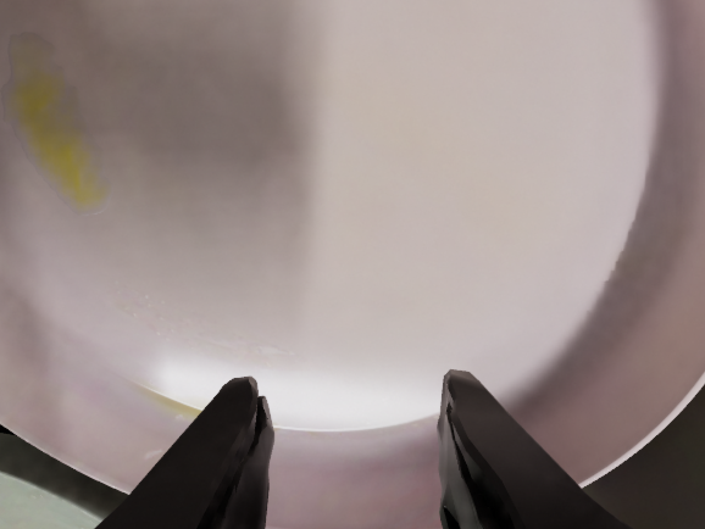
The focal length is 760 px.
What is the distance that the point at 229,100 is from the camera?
0.455 feet

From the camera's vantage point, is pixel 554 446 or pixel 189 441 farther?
pixel 554 446

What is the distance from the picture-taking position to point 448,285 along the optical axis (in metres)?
0.15

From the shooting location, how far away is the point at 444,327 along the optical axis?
0.16 m

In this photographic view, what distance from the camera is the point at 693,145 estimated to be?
4.78 inches

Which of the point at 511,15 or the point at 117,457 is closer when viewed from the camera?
the point at 511,15

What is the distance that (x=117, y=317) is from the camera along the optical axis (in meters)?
0.18

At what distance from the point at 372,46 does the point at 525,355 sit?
0.07 metres

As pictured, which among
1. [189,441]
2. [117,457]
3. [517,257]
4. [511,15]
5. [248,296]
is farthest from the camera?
[117,457]

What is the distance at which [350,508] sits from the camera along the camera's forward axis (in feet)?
0.59

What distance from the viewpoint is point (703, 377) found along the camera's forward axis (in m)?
0.13

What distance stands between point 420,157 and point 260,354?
6.5 cm

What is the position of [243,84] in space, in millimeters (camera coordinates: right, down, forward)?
(-20, -33, 136)

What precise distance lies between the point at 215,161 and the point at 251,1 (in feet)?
0.11

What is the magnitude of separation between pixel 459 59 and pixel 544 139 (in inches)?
0.79

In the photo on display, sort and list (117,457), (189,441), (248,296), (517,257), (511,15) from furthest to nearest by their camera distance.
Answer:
(117,457), (248,296), (517,257), (511,15), (189,441)

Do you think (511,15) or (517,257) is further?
(517,257)

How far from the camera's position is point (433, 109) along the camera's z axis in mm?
131

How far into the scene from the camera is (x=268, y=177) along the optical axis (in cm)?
14.7

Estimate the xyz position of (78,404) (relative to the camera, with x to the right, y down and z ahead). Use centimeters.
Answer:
(-7.0, 3.6, 19.2)

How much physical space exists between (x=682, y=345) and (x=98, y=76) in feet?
0.38

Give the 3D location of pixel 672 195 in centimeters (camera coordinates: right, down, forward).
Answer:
(5.3, -1.1, 12.8)
